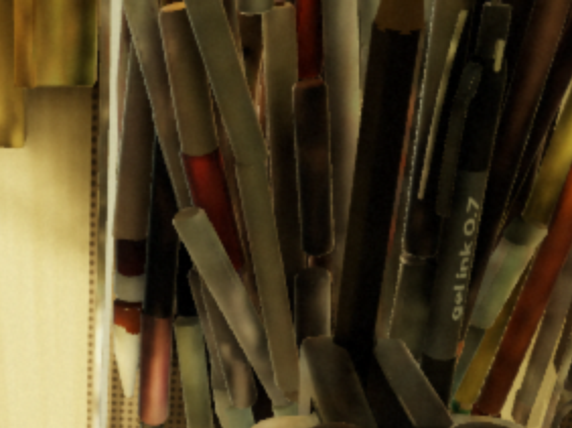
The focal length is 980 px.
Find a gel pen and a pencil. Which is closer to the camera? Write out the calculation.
Gel pen: at (473, 138), depth ~ 26.6 cm
Pencil: at (366, 209), depth ~ 14.6 cm
Compare the depths: 14.6 < 26.6
Answer: pencil
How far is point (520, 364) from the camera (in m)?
0.317
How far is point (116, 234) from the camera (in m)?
0.294
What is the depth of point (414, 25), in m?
0.131
